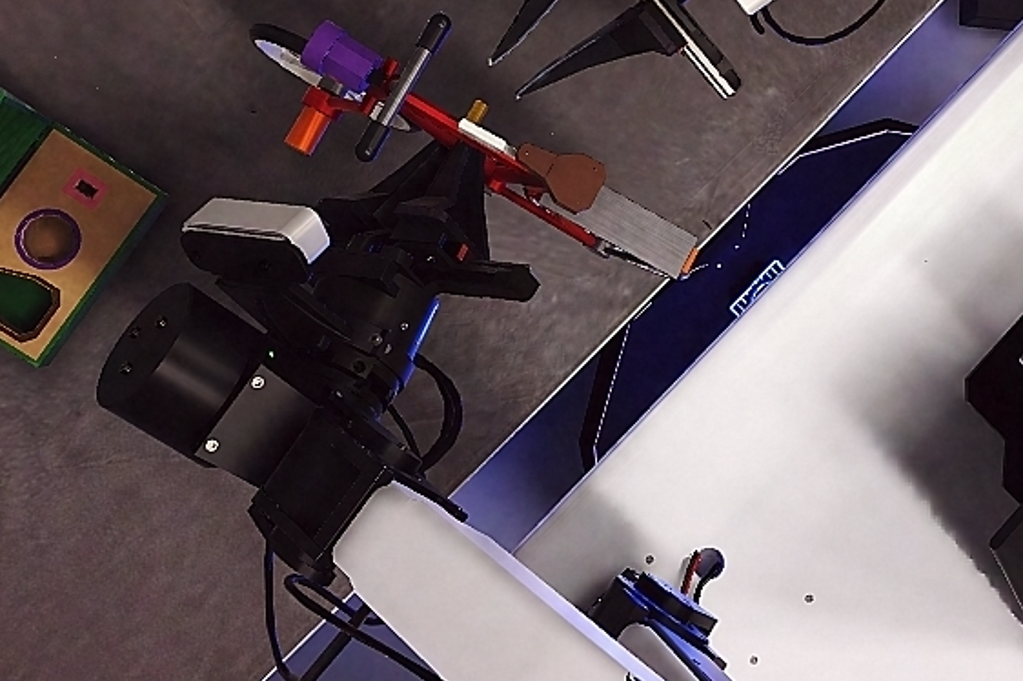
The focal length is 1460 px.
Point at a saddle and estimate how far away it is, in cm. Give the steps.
Pixel: (577, 192)
Edges: (517, 152), (596, 192)
Apparent size = √((596 - 517)² + (192 - 152)²) = 89 px
Actual size ≈ 4.1 cm
Depth = focal length × actual size / apparent size = 1460 × 4.1 / 89 = 67.3 cm
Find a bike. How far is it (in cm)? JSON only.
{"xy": [617, 219], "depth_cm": 72.6}
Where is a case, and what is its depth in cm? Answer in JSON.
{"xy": [50, 261], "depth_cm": 81.6}
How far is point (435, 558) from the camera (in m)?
0.545
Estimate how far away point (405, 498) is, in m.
0.571
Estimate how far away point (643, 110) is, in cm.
90.2
